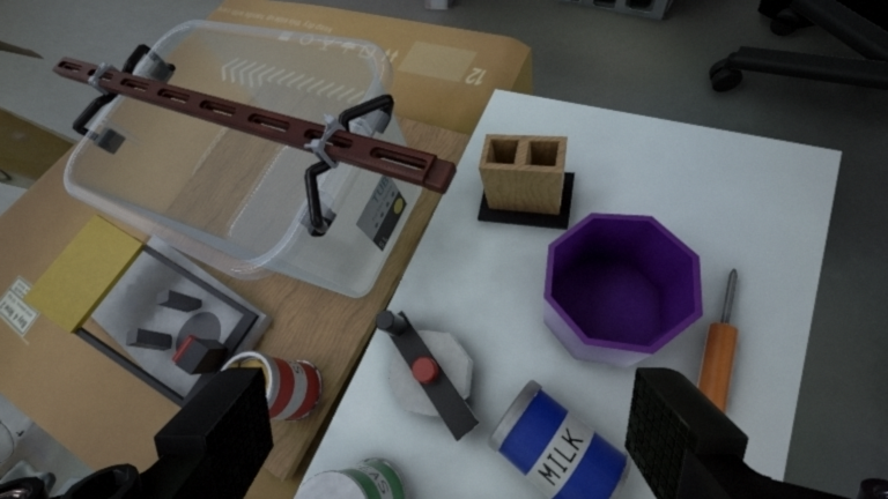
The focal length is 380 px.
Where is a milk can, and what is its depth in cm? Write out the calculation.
Pixel: (585, 454)
Edge pixels: (536, 486), (584, 424)
Span in pixels = sqrt((584 - 536)^2 + (486 - 424)^2) = 78 px
True span ≈ 4.8 cm
Distance = focal length * true span / span in pixels = 380 * 4.8 / 78 = 23.4 cm
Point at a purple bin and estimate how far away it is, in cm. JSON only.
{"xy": [619, 276], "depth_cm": 29.4}
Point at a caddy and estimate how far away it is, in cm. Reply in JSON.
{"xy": [510, 190], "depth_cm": 30.7}
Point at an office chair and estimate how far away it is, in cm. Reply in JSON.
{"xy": [836, 15], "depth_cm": 65.1}
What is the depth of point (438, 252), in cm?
34.7
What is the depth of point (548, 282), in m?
0.235
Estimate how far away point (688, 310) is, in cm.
22.0
